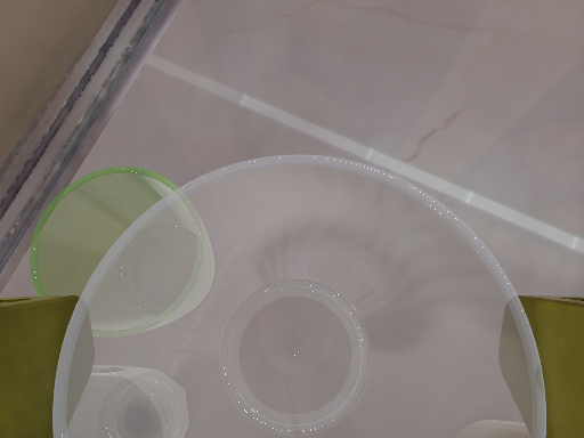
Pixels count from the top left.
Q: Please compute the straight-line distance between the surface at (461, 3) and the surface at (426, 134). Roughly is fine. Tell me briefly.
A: approx 4 in
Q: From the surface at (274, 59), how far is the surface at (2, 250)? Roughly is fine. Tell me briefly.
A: ~9 in
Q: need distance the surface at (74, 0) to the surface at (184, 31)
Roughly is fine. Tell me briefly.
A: Around 4 in.
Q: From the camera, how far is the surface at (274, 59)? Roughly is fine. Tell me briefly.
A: Around 12 in.
